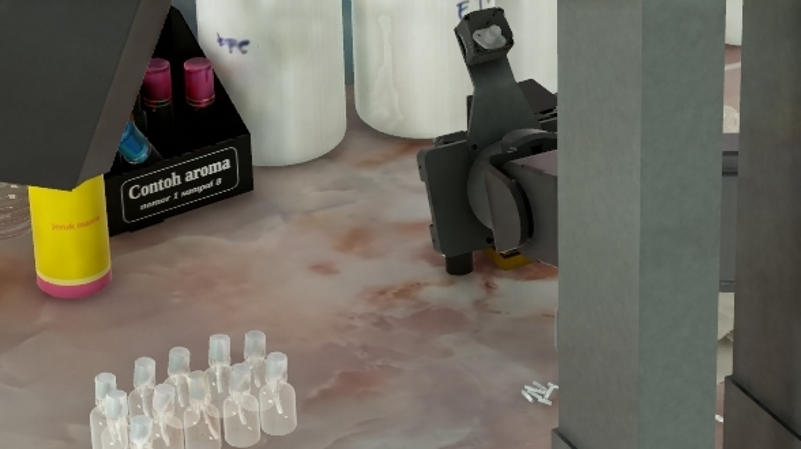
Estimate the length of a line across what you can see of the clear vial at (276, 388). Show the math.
True span ≈ 5.0 cm
Edge pixels: (274, 352), (279, 435)
Span in the image = √((279 - 274)² + (435 - 352)²) = 83 px
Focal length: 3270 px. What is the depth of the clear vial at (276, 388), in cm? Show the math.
Distance = focal length × true span / span in the image = 3270 × 5.0 / 83 = 197.0 cm
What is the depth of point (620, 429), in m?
1.457
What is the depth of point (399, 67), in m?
2.185
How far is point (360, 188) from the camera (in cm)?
215.8
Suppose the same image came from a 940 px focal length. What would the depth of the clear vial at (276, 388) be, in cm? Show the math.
Distance = focal length × true span / span in the image = 940 × 5.0 / 83 = 56.6 cm
